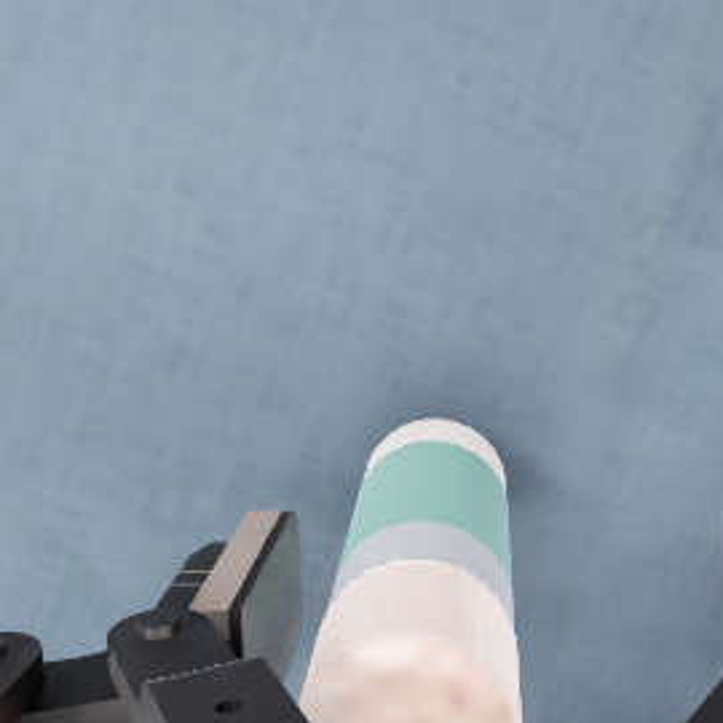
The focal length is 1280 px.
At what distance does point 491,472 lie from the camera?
21.3 centimetres

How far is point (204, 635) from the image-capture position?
0.155m

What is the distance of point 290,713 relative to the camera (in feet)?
0.414

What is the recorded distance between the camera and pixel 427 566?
0.163 m

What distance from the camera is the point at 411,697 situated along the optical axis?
5.74 inches

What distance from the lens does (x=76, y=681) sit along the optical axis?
15.6 cm

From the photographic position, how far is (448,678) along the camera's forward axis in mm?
145

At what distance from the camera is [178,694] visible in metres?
0.131

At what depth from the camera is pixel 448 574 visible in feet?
0.531
